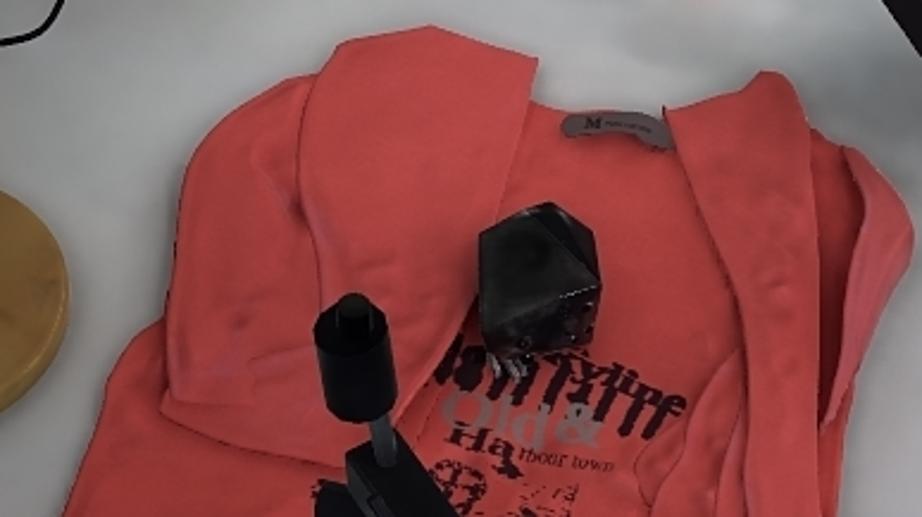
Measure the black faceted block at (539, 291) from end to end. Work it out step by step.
Actual size ≈ 7.1 cm
Edge pixels: (526, 209), (549, 354)
Apparent size = sqrt((549 - 526)^2 + (354 - 209)^2) = 147 px
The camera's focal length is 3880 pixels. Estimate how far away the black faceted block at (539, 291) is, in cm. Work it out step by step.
Distance from the camera = focal length * actual size / apparent size = 3880 * 7.1 / 147 = 187.4 cm
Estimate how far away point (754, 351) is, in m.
1.872
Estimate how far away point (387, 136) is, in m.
1.974
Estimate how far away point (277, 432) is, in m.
1.852
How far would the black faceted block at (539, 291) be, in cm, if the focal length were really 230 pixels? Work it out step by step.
Distance from the camera = focal length * actual size / apparent size = 230 * 7.1 / 147 = 11.1 cm
